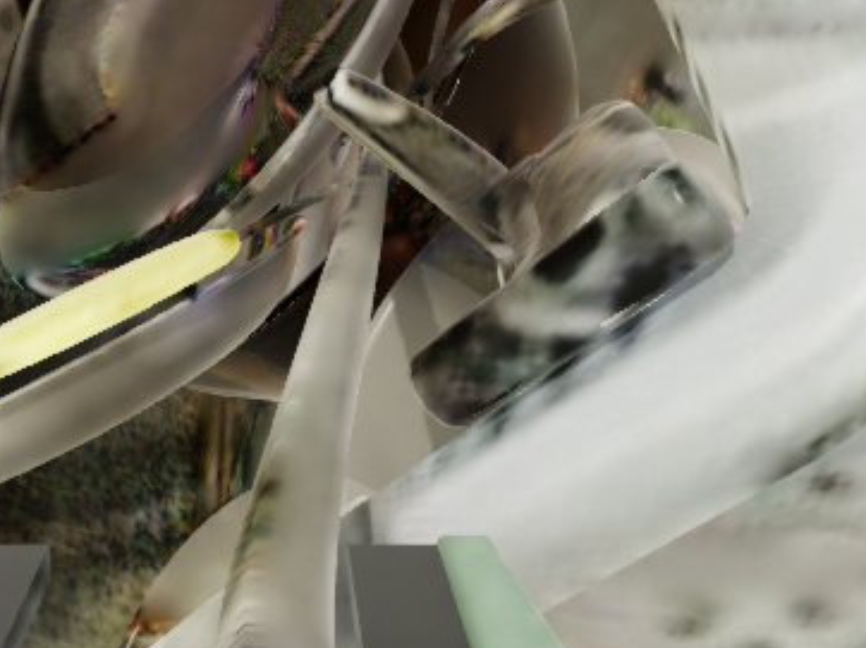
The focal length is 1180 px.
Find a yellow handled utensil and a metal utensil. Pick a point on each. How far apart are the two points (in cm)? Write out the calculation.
Yellow handled utensil: at (72, 321), depth ≈ 31.5 cm
Metal utensil: at (424, 144), depth ≈ 28.5 cm
Offset in the image plane ≈ 9.8 cm
Depth offset = 31.5 − 28.5 = 3.0 cm
Straight-line distance = √(offset in the image plane² + depth offset²) = √(9.8² + 3.0²) = 10.2 cm
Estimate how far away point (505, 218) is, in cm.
25.7
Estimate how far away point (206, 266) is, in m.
0.341
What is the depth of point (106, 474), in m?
0.499
